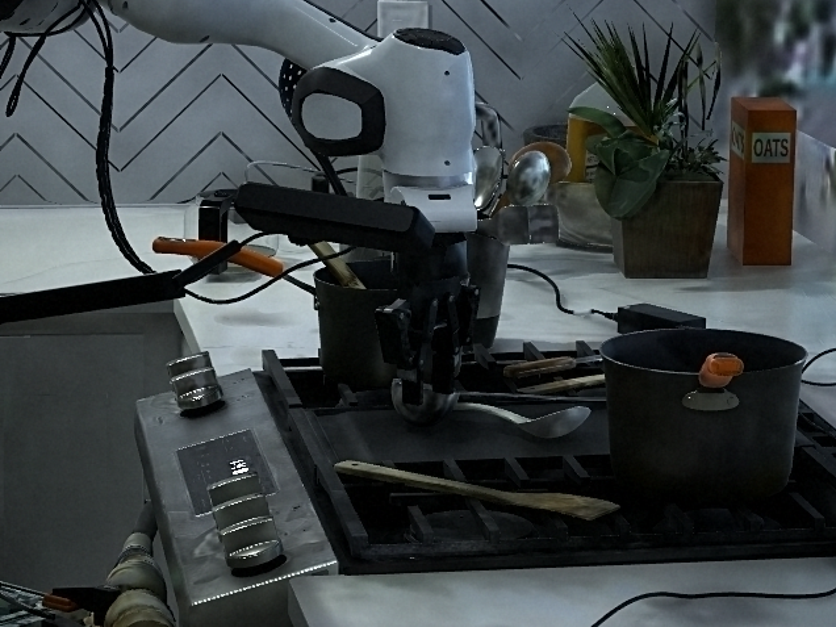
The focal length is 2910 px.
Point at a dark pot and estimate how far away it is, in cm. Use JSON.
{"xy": [696, 425], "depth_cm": 262.2}
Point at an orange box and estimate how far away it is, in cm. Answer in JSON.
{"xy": [757, 193], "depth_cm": 396.1}
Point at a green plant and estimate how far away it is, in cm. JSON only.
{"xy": [647, 204], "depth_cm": 384.4}
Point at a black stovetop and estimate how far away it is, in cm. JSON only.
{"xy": [560, 538], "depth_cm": 257.5}
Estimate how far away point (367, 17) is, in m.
4.372
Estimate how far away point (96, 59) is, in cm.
431.0
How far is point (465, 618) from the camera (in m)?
2.410
